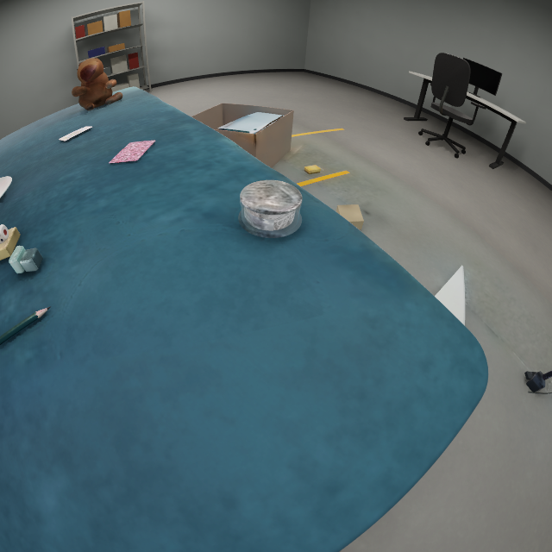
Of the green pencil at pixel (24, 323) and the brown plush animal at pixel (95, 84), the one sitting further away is the brown plush animal.
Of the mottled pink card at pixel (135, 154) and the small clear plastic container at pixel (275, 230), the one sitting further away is the mottled pink card.
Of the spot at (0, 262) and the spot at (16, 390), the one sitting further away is the spot at (0, 262).
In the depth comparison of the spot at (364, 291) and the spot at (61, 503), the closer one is the spot at (61, 503).
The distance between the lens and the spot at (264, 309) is 211mm.
